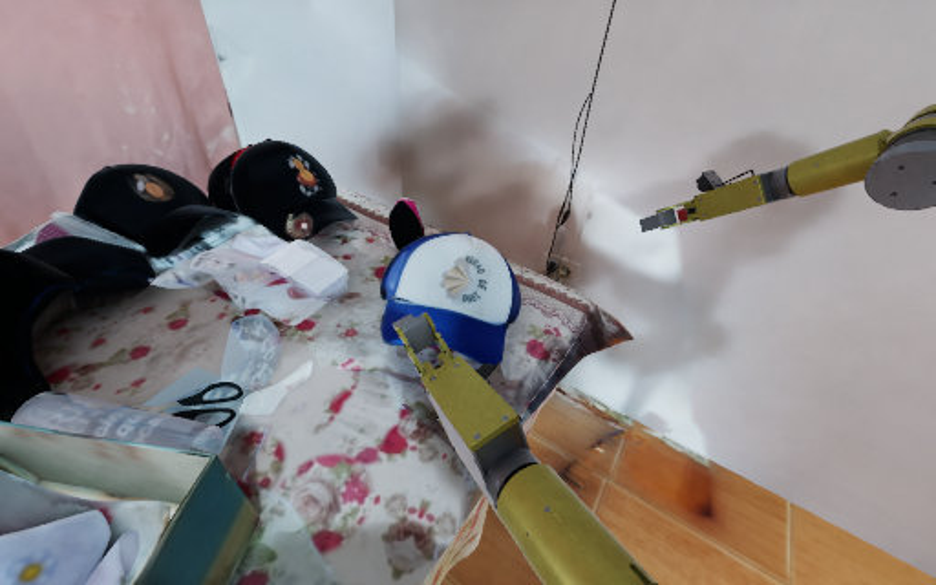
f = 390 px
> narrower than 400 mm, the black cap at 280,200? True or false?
True
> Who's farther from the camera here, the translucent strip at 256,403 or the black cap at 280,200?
The black cap
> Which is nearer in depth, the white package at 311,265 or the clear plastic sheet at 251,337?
The clear plastic sheet
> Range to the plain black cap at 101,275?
Around 553 mm
